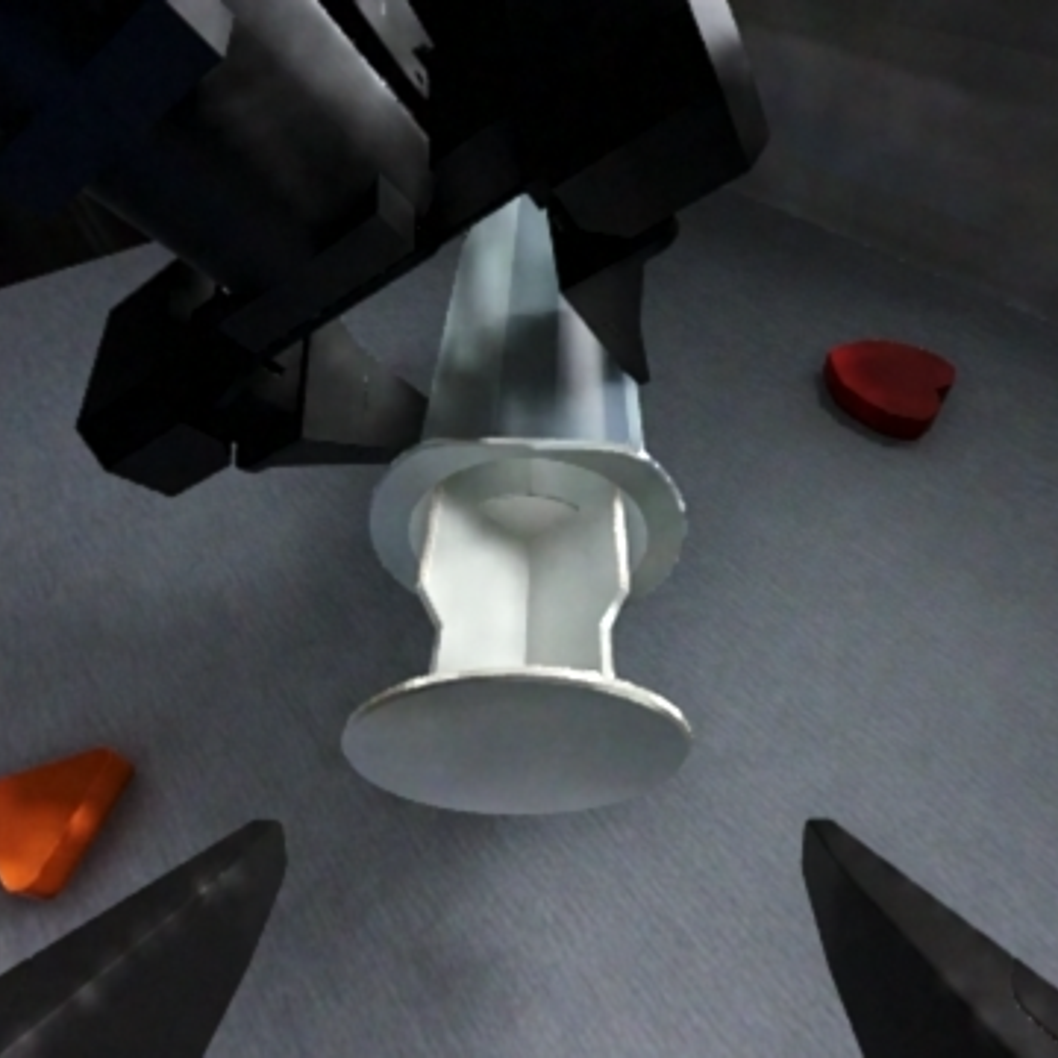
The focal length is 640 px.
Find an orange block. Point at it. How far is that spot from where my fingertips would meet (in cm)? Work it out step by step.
Where the fingertips would meet: pixel (544, 846), depth ≈ 10.8 cm
Orange block: pixel (45, 833), depth ≈ 18.4 cm
Forward = object depth − fingertip depth = 18.4 − 10.8 = 7.6 cm
Right of the fingertips ≈ -14.8 cm
Down from the fingertips ≈ 3.3 cm
Distance = √(forward² + right² + down²) = √(7.6² + (-14.8)² + 3.3²) = 17.0 cm
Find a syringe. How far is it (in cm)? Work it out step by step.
Position in the image: (495, 474)
Edges: (373, 489), (686, 525)
Size in pixels = √((686 − 373)² + (525 − 489)²) = 315 px
Real size ≈ 8.0 cm
Distance from the camera = focal length × real size / size in pixels = 640 × 8.0 / 315 = 16.3 cm
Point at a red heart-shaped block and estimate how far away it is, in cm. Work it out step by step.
Position in the image: (880, 392)
Edges: (828, 354), (939, 409)
Size in pixels = √((939 − 828)² + (409 − 354)²) = 124 px
Real size ≈ 6.0 cm
Distance from the camera = focal length × real size / size in pixels = 640 × 6.0 / 124 = 31.0 cm
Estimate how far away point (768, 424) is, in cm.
31.6
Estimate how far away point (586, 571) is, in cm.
15.1
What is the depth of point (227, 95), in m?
0.11
